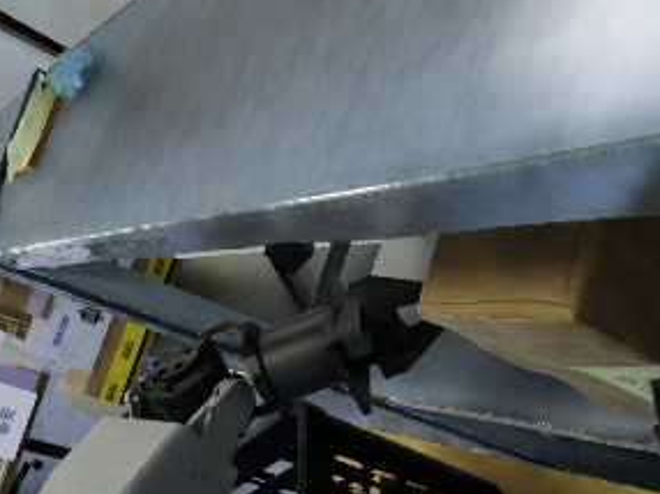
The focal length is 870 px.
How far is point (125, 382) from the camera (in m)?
1.566
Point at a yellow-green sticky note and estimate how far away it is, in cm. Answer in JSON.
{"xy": [31, 116], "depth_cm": 73.2}
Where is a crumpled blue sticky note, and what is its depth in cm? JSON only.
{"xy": [75, 61], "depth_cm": 63.9}
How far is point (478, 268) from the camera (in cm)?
52.1
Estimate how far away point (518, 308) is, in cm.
48.2
